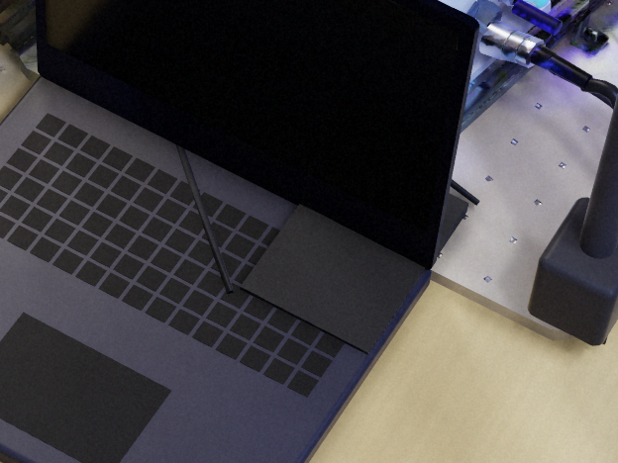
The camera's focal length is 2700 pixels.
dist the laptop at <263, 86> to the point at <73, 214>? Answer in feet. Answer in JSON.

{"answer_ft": 0.6}

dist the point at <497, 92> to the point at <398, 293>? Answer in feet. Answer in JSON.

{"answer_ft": 0.7}

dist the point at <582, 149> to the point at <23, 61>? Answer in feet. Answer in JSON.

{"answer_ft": 1.4}

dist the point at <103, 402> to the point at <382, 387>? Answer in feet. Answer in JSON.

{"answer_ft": 0.6}

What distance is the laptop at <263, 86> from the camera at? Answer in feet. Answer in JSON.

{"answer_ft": 6.1}

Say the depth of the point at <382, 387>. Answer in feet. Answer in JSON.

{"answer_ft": 6.2}

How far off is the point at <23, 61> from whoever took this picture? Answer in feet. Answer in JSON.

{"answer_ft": 6.6}

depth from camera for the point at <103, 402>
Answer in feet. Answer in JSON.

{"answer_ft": 6.0}

